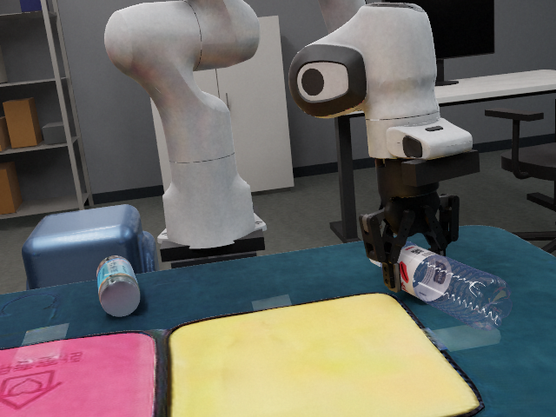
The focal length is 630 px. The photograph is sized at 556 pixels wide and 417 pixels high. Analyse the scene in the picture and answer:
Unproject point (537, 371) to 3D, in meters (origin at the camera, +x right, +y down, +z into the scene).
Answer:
(0.251, 0.157, 0.614)

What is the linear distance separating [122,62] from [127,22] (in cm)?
5.9

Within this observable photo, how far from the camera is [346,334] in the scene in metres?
0.719

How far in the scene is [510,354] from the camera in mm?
650

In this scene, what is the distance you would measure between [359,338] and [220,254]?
1.278ft

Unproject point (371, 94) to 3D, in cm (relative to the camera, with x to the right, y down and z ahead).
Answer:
(10.9, -13.3, 73.8)

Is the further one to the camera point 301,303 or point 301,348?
point 301,303

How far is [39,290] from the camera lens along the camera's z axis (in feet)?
3.154

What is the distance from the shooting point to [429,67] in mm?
722

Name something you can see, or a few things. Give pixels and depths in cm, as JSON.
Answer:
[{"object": "clear water bottle", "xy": [446, 288], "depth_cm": 71.0}]

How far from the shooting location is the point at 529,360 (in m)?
0.633

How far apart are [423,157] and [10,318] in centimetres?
59.0

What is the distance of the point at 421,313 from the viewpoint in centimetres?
76.0

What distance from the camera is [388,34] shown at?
2.321 feet

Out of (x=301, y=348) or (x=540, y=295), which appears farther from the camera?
(x=540, y=295)

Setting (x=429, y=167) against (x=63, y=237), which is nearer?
(x=429, y=167)

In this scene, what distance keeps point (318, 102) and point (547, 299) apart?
14.30 inches

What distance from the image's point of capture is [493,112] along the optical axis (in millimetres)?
2587
